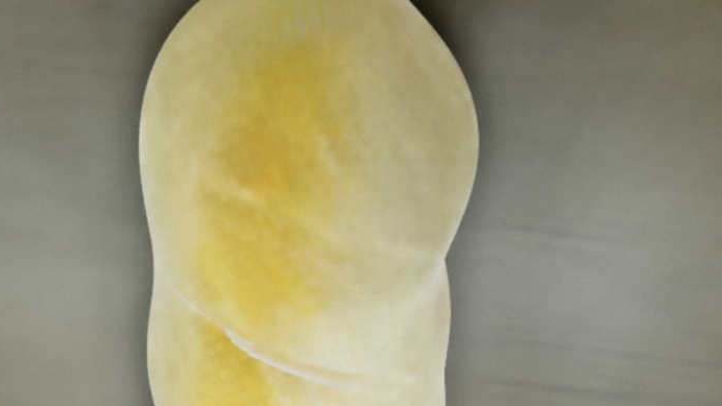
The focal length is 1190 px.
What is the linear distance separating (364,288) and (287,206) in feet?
0.037

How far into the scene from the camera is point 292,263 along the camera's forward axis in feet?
0.321

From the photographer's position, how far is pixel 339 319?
103 mm

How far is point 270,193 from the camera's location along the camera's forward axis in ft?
0.309

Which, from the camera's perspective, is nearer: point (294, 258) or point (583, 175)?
point (294, 258)

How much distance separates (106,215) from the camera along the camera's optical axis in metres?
0.126

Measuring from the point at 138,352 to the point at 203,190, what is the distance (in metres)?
0.051

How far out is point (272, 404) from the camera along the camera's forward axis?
0.113 m

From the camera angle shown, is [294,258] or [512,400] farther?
[512,400]

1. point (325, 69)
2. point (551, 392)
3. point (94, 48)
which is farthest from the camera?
point (551, 392)

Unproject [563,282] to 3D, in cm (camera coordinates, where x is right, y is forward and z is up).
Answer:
(2.3, 13.7, -0.9)

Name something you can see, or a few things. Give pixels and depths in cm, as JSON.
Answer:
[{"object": "yellow bread roll toy", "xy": [266, 174], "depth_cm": 9.3}]

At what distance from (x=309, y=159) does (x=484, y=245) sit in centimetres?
4.4

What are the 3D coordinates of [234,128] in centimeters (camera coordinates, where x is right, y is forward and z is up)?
(-1.0, 9.3, 0.6)

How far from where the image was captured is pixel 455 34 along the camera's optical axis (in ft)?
0.370

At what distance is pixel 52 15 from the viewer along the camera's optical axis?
4.28 inches

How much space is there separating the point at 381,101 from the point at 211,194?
1.6 cm

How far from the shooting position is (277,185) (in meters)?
0.094
